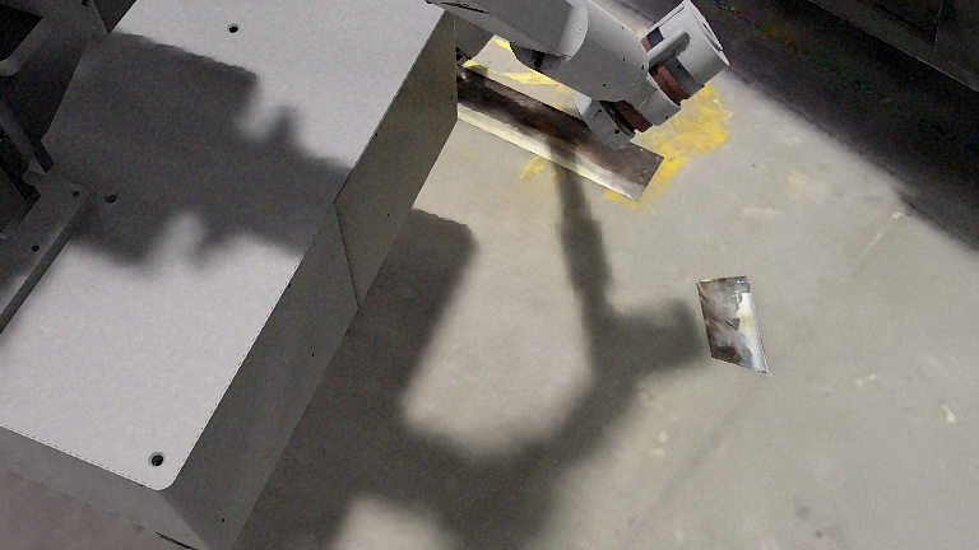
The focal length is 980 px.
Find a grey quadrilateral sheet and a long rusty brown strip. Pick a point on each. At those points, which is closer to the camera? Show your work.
Grey quadrilateral sheet: pixel (727, 341), depth ≈ 123.6 cm
Long rusty brown strip: pixel (561, 143), depth ≈ 139.5 cm
Compare the depths: 123.6 < 139.5
Answer: grey quadrilateral sheet
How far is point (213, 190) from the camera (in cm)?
86.7
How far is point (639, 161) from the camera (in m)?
1.38
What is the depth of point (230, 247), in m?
0.84
